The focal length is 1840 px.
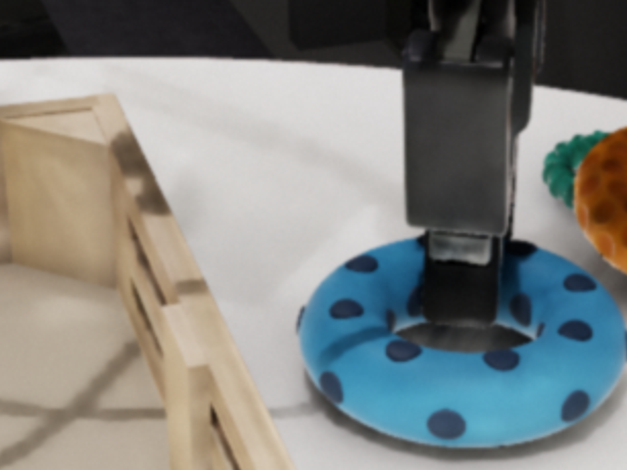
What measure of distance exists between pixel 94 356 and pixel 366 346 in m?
0.09

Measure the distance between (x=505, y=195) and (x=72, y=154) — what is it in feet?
0.50

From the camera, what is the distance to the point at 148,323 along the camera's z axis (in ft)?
1.80

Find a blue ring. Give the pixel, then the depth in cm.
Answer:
[419, 391], 50.2 cm

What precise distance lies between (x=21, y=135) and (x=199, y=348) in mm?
147

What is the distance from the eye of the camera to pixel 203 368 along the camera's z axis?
0.46 m

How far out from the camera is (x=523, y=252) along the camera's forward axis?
0.56 m

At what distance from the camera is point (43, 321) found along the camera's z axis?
57.3cm

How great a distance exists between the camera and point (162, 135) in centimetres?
69.9

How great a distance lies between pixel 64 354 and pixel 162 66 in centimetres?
22.7

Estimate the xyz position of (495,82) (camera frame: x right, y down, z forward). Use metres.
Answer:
(0.046, -0.039, 0.465)

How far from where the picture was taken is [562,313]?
0.53 meters

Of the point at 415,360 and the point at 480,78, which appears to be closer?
the point at 480,78

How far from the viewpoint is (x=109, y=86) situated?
2.424 ft

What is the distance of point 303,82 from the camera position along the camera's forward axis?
2.441 ft

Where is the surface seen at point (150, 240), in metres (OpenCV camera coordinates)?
(-0.045, 0.001, 0.514)

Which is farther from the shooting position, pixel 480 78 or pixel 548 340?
pixel 548 340
